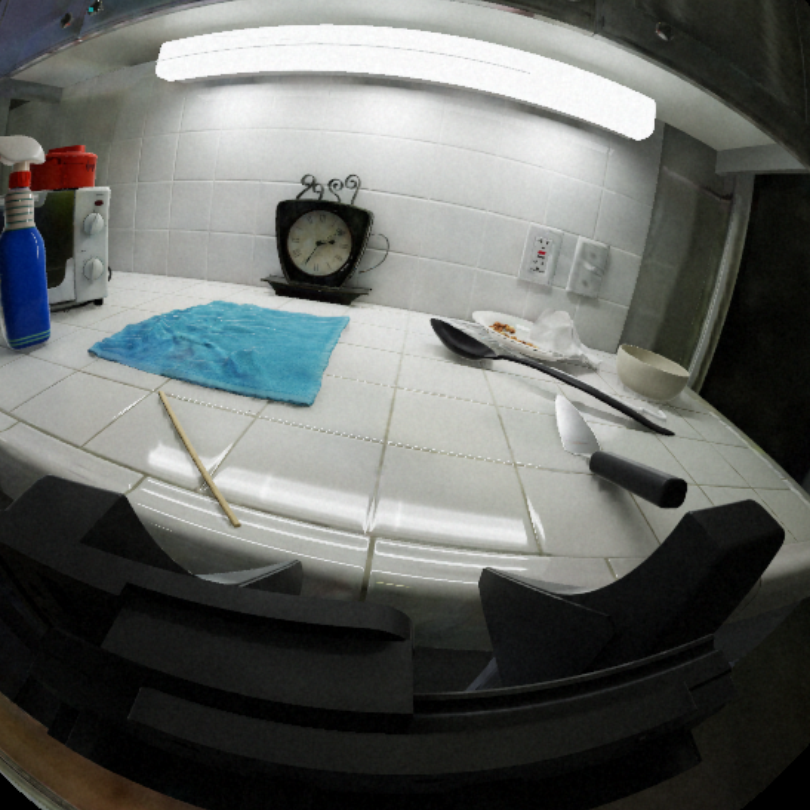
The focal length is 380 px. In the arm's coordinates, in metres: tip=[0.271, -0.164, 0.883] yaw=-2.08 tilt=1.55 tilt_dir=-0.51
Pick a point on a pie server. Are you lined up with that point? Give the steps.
Pie server: at (579, 430)
Spot straight below the gripper: (325, 786)
Offset right in the picture ≈ 0.202 m
Offset up in the picture ≈ 0.221 m
Picture right, in the arm's axes = (cos(yaw), sin(yaw)) = (cos(-2.08), sin(-2.08)) = (-0.487, -0.873)
Picture up, in the arm's axes = (-sin(yaw), cos(yaw)) = (0.873, -0.487)
Move = offset right · picture right + offset up · picture up = 0.202 · (-0.487, -0.873) + 0.221 · (0.873, -0.487) = (0.095, -0.284) m
New position = tip + move = (0.271, -0.164) + (0.095, -0.284) = (0.366, -0.448) m
Distance to move = √(0.095² + (-0.284)²) = 0.299 m
Lined up (within 0.02 m)? 0.299 ≥ 0.02, so no
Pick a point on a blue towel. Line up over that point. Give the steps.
Blue towel: at (264, 356)
Spot straight below the gripper: (325, 786)
Offset right in the picture ≈ -0.143 m
Offset up in the picture ≈ 0.290 m
Picture right, in the arm's axes = (cos(yaw), sin(yaw)) = (cos(-2.08), sin(-2.08)) = (-0.487, -0.873)
Picture up, in the arm's axes = (-sin(yaw), cos(yaw)) = (0.873, -0.487)
Move = offset right · picture right + offset up · picture up = -0.143 · (-0.487, -0.873) + 0.290 · (0.873, -0.487) = (0.323, -0.016) m
New position = tip + move = (0.271, -0.164) + (0.323, -0.016) = (0.594, -0.180) m
Distance to move = √(0.323² + (-0.016)²) = 0.323 m
Lined up to begin with (within 0.02 m)? 0.323 ≥ 0.02, so no
